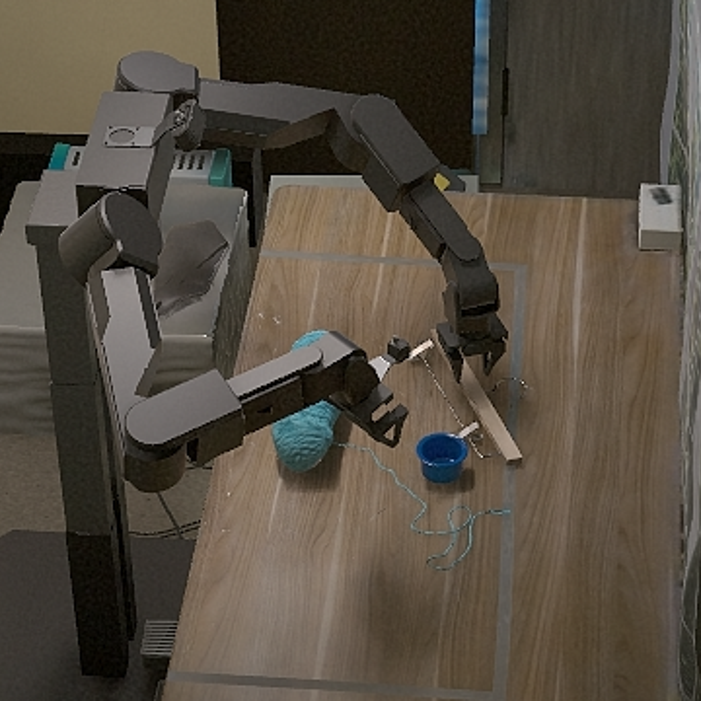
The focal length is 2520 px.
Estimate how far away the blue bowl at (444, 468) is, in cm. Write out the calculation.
True size ≈ 8.7 cm
Opposite edges: (442, 432), (442, 484)
Size in pixels = 484 - 432 = 52 px
Distance = focal length * true size / size in pixels = 2520 * 8.7 / 52 = 421.6 cm
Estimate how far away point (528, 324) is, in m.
4.279
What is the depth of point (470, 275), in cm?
400.1
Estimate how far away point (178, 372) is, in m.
5.316
